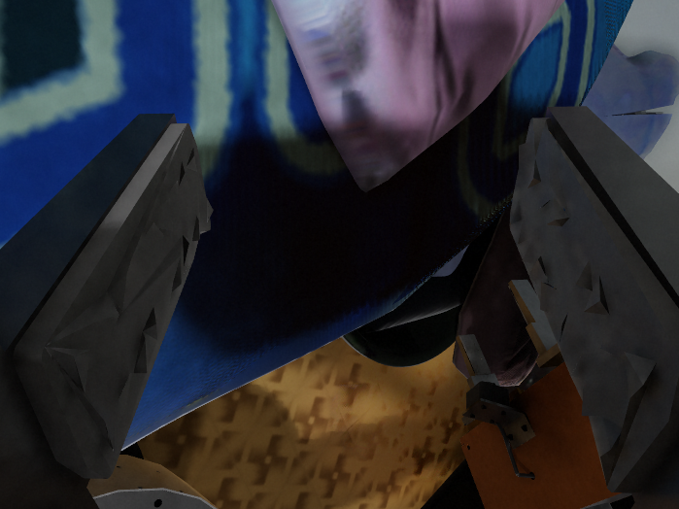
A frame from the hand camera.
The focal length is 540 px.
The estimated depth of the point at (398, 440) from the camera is 1.6m.
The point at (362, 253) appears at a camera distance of 0.2m.
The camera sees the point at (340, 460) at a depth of 1.5m.
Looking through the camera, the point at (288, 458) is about 1.4m away.
